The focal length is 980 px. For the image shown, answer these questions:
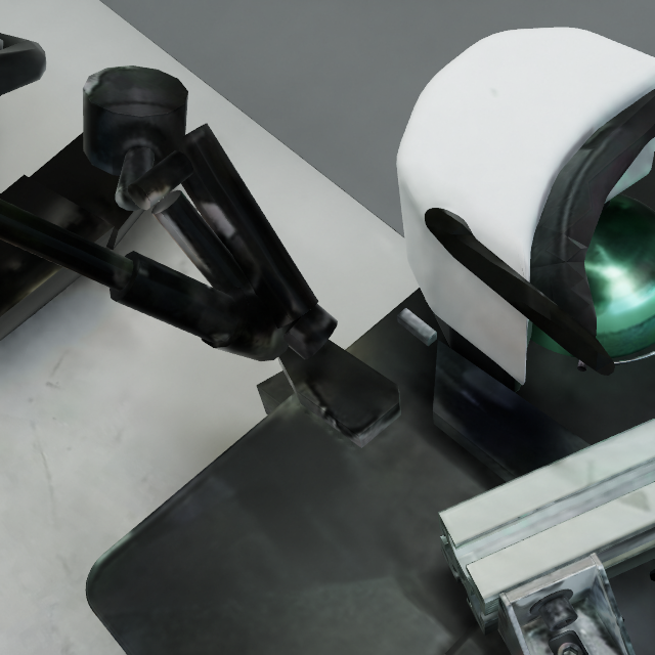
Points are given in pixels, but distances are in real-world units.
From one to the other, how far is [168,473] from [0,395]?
28.7 cm

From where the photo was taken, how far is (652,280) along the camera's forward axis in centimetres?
46.0

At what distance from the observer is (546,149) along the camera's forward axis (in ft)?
1.307

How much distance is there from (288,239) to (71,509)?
49.7 cm

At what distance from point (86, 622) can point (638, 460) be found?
93.7 cm

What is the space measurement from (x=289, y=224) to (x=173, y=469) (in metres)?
0.422

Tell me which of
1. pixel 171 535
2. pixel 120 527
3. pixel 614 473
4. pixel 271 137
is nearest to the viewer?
pixel 614 473

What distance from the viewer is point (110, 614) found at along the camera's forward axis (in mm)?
432

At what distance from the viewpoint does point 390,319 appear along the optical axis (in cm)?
50.3

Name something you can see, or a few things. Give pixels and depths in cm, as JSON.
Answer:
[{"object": "white headgear", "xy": [483, 187], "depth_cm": 39.1}]

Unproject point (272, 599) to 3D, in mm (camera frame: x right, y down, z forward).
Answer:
(-24, 118, 427)

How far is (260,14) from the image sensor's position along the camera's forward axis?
176.6 cm

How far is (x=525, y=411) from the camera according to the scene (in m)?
0.449

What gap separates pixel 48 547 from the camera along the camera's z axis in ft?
4.051

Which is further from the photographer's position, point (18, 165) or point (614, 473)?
point (18, 165)

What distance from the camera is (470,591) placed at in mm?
383

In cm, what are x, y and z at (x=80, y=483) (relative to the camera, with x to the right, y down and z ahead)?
(-32.2, 20.3, 128.0)

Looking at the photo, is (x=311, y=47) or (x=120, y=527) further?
(x=311, y=47)
